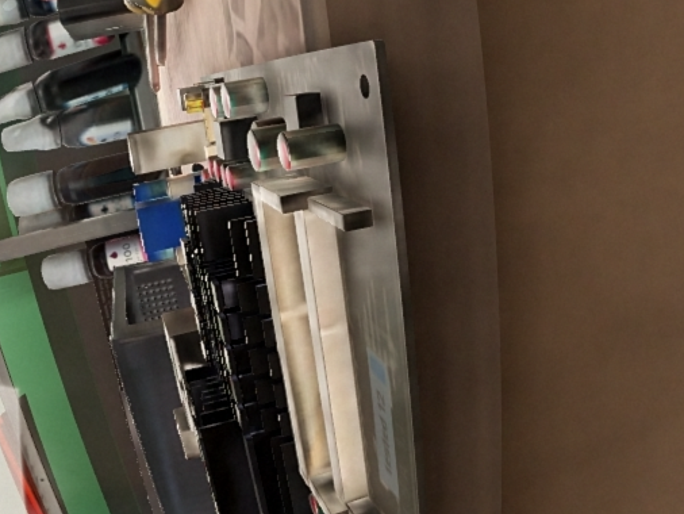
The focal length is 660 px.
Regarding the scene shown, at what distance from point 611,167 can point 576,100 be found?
0.024m

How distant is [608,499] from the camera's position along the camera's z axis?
8.59 inches

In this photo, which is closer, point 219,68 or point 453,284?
point 453,284

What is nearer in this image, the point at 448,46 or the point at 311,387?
the point at 448,46

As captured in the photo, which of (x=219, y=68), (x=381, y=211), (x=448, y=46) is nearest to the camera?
(x=381, y=211)

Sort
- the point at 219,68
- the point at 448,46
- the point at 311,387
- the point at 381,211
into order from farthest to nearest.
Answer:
the point at 219,68, the point at 311,387, the point at 448,46, the point at 381,211

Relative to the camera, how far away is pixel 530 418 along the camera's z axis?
0.193 meters

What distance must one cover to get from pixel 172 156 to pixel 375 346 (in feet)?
0.464

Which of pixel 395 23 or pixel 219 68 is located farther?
pixel 219 68

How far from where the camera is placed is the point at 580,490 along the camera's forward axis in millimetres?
210

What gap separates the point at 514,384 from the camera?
18.7 centimetres

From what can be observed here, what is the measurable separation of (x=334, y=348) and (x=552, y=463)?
4.43 inches

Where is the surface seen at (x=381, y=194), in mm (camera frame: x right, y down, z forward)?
(6, -9, 97)

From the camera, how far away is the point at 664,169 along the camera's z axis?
189 millimetres

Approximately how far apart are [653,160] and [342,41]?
0.394 feet

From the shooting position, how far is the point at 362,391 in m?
0.127

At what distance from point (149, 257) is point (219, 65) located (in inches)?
3.15

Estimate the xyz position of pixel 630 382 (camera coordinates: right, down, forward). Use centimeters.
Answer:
(9.7, 4.2, 20.6)

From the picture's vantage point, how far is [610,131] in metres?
0.178

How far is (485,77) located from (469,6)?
4.1 cm

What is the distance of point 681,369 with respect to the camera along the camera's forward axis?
0.215 metres

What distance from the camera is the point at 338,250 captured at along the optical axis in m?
0.123

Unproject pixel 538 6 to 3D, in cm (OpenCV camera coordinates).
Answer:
(5.2, -6.6, 16.0)
